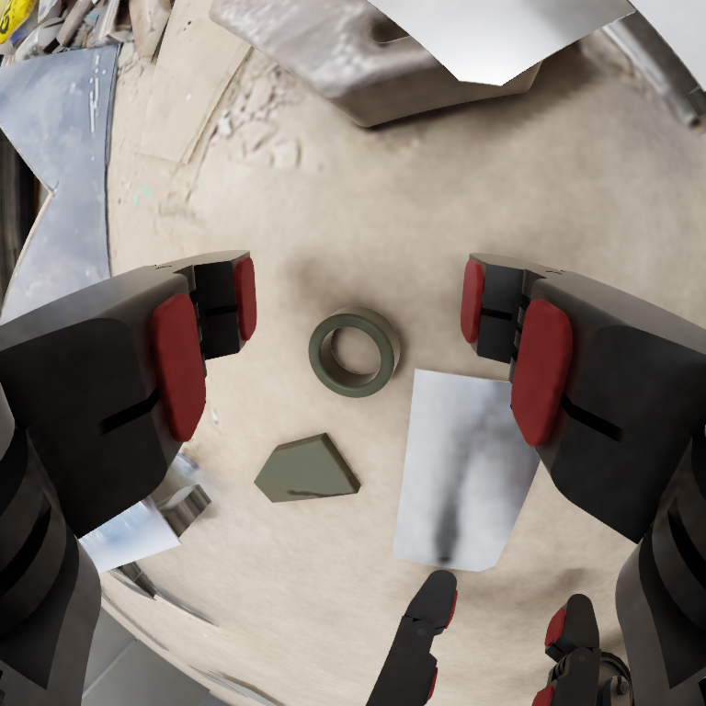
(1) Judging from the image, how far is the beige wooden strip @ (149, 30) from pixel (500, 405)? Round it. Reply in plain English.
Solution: The distance separating the beige wooden strip @ (149, 30) and pixel (500, 405) is roughly 15 inches.
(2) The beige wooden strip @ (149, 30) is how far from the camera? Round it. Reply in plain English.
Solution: The range from the camera to the beige wooden strip @ (149, 30) is 6 inches.
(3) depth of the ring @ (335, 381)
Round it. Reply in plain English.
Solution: The z-distance from the camera to the ring @ (335, 381) is 9 inches.
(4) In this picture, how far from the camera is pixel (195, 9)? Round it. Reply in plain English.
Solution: The distance between the lens and pixel (195, 9) is 6 inches.
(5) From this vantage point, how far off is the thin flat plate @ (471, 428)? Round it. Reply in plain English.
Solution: The camera is separated from the thin flat plate @ (471, 428) by 9 inches.
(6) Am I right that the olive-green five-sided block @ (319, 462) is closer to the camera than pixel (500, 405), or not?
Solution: No
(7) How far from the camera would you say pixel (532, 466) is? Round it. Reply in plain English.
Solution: Pixel (532, 466) sits 9 inches from the camera.
